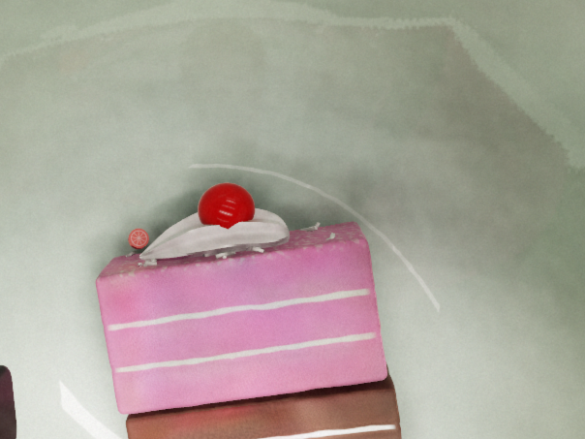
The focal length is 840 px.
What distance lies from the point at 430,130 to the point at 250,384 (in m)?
0.071

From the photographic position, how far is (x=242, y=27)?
176mm

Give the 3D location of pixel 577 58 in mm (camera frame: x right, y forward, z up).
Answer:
(48, 144, 27)

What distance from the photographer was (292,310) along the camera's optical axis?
190 millimetres

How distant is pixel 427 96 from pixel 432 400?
0.267 ft

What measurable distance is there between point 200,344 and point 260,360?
0.014 m

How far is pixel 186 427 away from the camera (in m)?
0.192

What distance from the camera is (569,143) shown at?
0.551 ft

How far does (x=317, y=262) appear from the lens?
0.188 metres

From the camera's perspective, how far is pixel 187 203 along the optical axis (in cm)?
21.0

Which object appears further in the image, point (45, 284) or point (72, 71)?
point (45, 284)

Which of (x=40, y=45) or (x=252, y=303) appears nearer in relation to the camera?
(x=40, y=45)

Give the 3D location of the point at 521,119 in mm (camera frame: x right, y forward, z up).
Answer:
(46, 173, 20)

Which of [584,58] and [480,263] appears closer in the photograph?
[584,58]

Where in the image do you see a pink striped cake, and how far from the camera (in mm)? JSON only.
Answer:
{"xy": [227, 292], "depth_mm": 188}

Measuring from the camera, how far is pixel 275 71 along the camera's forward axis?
0.189 metres

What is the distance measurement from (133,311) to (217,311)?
19mm

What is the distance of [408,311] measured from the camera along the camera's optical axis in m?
0.218
